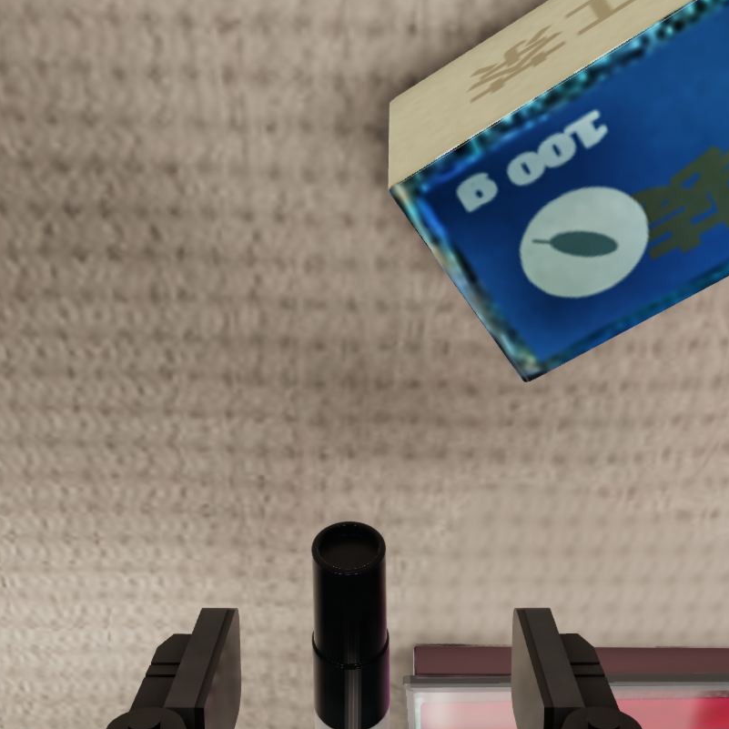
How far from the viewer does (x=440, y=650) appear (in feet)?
1.037

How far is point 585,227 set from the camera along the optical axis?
0.184 metres

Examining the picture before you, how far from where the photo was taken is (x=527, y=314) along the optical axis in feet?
0.637

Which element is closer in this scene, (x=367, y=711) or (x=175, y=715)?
(x=175, y=715)

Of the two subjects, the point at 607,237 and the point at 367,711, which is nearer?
the point at 607,237

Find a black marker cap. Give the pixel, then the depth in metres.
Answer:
(335, 663), 0.204 metres

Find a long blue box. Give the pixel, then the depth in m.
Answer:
(544, 136), 0.174 m

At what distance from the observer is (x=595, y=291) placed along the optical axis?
0.191 m

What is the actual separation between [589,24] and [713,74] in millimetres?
26

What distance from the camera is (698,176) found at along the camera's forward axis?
0.178 meters

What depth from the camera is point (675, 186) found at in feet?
0.587

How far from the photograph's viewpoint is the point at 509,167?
17.7 centimetres

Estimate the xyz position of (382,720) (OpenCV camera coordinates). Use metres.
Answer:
(0.004, 0.073, 0.218)

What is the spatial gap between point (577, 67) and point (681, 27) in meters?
0.017

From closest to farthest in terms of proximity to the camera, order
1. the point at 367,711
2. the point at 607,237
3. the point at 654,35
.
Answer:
the point at 654,35 < the point at 607,237 < the point at 367,711

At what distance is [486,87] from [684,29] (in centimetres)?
3.9

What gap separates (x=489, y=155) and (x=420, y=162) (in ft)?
0.040

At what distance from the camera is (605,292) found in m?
0.191

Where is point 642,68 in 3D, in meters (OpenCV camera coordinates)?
(0.046, -0.049, 0.167)
